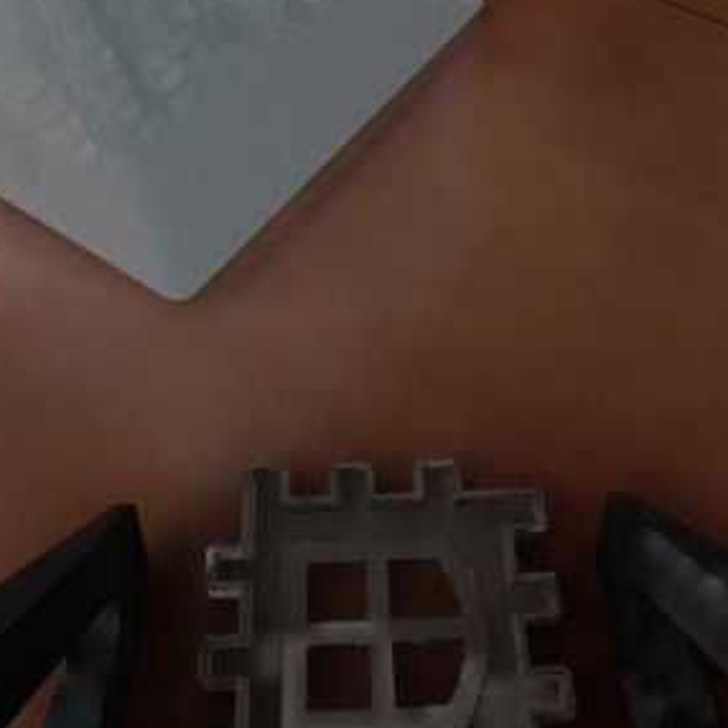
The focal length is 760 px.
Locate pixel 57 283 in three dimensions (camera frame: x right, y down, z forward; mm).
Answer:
(-61, -15, 154)

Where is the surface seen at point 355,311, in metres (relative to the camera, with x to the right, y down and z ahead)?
(-0.002, -0.010, 0.149)

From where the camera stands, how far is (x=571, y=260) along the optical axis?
156 mm

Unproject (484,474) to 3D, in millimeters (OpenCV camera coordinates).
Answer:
(21, 19, 130)

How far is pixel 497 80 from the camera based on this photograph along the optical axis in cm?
18.5

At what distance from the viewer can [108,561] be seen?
0.100 metres

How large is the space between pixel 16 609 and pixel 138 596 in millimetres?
37

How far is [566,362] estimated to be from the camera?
5.61 inches

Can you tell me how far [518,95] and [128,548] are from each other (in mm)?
134

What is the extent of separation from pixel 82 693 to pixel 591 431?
0.092m

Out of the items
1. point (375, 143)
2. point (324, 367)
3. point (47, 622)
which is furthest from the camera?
point (375, 143)

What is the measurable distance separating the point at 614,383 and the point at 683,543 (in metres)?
0.052

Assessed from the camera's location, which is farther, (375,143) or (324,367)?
(375,143)

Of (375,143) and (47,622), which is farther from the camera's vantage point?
(375,143)

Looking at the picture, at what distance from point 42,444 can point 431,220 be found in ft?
0.288

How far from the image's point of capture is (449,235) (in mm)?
160

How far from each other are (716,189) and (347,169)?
0.079 metres

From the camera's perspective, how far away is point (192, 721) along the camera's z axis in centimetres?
10.9

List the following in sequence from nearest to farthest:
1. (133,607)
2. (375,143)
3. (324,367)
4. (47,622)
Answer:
(47,622) → (133,607) → (324,367) → (375,143)

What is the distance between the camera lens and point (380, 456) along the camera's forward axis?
0.132 m

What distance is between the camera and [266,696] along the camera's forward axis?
0.108 metres

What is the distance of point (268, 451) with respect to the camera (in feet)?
0.437

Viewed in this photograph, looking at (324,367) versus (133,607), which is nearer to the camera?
(133,607)
